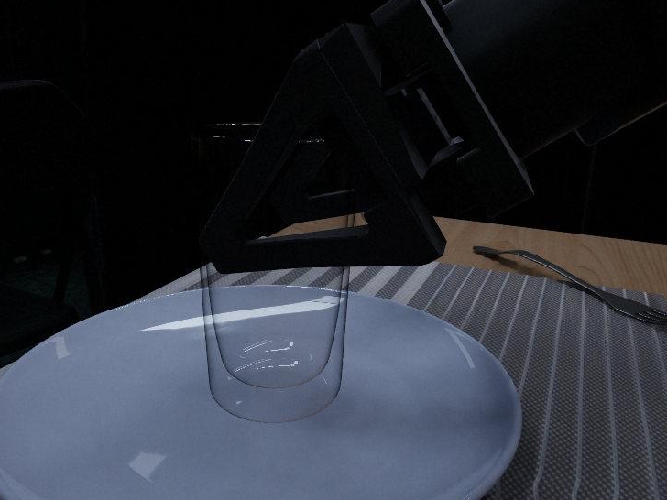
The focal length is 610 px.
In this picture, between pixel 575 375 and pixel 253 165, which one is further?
pixel 575 375

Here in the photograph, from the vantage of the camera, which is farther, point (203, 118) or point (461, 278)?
point (203, 118)

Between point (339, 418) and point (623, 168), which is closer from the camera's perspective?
point (339, 418)

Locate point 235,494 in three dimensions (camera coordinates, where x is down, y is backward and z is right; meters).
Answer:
(0.080, -0.199, -0.032)

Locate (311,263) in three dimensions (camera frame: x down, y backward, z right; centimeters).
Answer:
(0.4, -18.9, -0.7)

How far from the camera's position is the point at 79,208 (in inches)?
42.55

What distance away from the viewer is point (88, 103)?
1.678 metres

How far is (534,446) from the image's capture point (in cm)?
23.6

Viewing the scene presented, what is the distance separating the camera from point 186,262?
65.94 inches

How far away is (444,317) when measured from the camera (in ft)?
1.168

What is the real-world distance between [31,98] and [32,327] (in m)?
0.399

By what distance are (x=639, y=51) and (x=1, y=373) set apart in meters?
0.283

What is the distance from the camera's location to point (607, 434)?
0.805 ft

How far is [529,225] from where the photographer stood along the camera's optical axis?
5.441ft

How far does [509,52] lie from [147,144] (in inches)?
73.39

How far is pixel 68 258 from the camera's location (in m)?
1.139

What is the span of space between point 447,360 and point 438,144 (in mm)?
99
